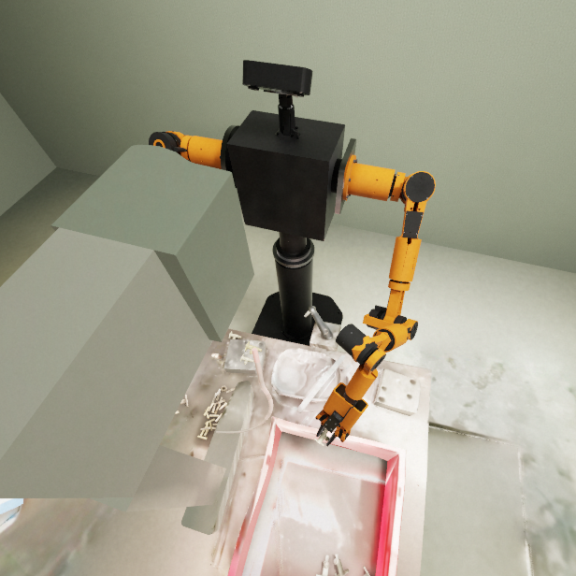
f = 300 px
Point (x=1, y=487) lies at a distance from the grey block at (x=234, y=358) of about 34.6 inches.
Point (x=344, y=64) lies at a distance from the grey machine at (x=111, y=368) of about 82.3 inches.
Point (x=404, y=90) lies at a distance from point (x=289, y=469) of about 81.1 inches.
Point (x=144, y=389) lies at a distance from point (x=223, y=158) of about 27.3 inches.
Seen from the camera, the grey machine at (x=111, y=368) lies at a depth of 14.2 inches.
The z-distance from the camera to point (x=289, y=469) is 34.9 inches.
In this image, the depth of the grey block at (x=234, y=358) is roughly 44.6 inches.
